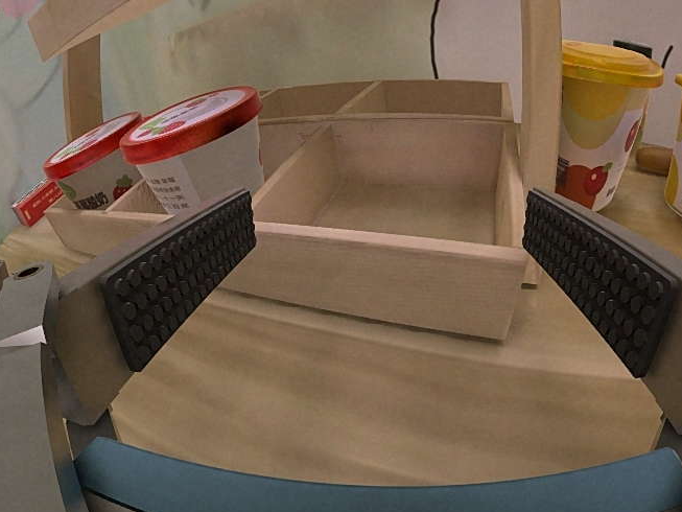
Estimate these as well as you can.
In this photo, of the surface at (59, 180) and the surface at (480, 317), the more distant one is the surface at (59, 180).
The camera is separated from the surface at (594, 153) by 175 millimetres.
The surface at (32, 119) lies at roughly 396 millimetres from the camera.
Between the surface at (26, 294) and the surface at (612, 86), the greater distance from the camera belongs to the surface at (612, 86).
